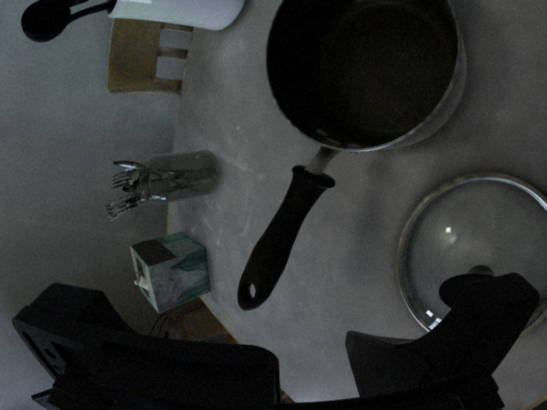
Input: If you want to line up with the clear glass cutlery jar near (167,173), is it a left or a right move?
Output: It's left for the clear glass cutlery jar near (167,173).
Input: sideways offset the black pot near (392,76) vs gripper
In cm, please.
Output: It's 10.0 cm right.
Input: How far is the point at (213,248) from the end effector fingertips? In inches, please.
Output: I estimate 14.8 in.
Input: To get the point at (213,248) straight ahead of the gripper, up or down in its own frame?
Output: In the gripper's own frame, the vertical direction toward the point at (213,248) is down.
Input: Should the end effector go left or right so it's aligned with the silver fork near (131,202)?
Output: Confirmed: left.
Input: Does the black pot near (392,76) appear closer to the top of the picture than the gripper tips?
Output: Yes.
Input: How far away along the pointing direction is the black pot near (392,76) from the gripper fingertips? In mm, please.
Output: It's 135 mm.
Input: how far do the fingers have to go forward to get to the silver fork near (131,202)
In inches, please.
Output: Around 9.3 in forward.
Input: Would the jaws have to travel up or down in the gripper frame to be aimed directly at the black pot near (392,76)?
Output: In the end effector's frame, the vertical direction toward the black pot near (392,76) is up.
